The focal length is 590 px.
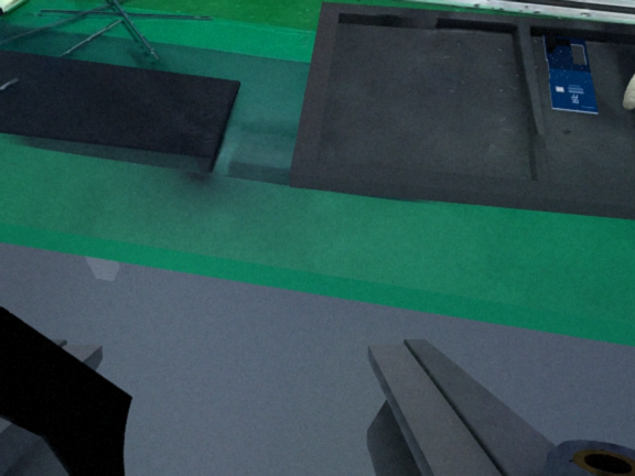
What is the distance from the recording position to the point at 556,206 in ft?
1.452

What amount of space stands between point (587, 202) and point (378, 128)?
0.546 feet

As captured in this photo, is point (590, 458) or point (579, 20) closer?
point (590, 458)

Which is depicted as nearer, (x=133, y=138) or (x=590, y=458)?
(x=590, y=458)

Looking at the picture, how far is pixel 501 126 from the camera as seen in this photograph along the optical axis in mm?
492

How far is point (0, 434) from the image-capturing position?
0.074 m

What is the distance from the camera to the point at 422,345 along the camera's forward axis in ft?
0.380

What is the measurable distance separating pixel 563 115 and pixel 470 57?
0.099 meters

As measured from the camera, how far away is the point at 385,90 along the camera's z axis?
0.512 m

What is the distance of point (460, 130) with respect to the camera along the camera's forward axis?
1.600 feet

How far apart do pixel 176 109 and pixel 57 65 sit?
0.125m

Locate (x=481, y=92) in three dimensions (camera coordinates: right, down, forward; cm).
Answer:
(14.1, -12.6, 51.5)

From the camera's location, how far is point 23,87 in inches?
19.56

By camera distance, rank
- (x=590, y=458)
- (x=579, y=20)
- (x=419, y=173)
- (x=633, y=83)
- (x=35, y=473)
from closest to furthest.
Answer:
1. (x=590, y=458)
2. (x=35, y=473)
3. (x=419, y=173)
4. (x=633, y=83)
5. (x=579, y=20)

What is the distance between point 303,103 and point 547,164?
0.196 meters

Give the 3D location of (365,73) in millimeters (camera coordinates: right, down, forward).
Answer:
(42, -147, 524)

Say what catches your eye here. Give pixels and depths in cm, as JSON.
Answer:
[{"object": "blue circuit board", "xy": [563, 85], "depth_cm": 51.8}, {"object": "dark grey tray", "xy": [486, 94], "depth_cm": 51.4}]

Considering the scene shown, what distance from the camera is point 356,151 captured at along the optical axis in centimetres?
47.0
